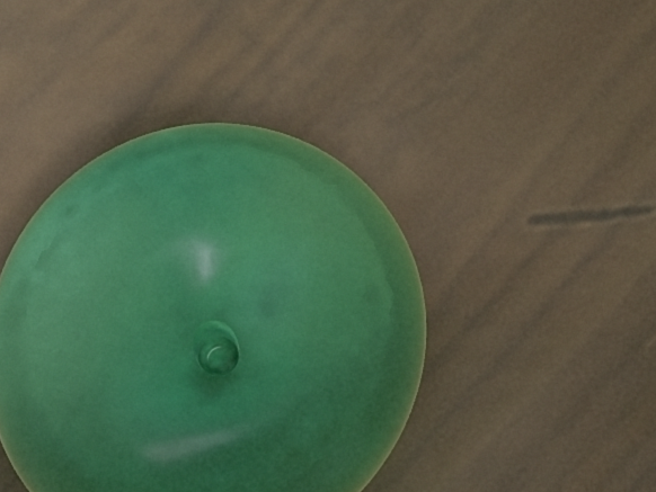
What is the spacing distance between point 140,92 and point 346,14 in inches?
1.55

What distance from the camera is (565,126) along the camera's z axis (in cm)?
66.8

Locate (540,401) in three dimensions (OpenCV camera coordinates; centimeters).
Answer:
(3.7, 2.7, 65.6)

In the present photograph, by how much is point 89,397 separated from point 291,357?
32mm

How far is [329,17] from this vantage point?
670 mm

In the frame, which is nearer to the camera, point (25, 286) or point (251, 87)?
point (25, 286)

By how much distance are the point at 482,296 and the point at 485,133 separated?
30mm

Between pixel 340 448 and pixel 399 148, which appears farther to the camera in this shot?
pixel 399 148

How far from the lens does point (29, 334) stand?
585 millimetres

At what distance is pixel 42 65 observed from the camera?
2.182ft

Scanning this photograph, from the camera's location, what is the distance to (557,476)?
65.3 centimetres

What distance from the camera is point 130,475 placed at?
0.579 metres

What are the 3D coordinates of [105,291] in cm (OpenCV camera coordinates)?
(-3.4, 0.7, 58.3)

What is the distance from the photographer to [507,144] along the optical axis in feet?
2.186

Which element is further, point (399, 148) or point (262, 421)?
point (399, 148)

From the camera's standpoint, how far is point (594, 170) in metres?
0.666

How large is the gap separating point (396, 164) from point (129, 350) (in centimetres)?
9.9

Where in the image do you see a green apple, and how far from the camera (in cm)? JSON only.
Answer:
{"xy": [162, 372], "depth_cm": 58.0}
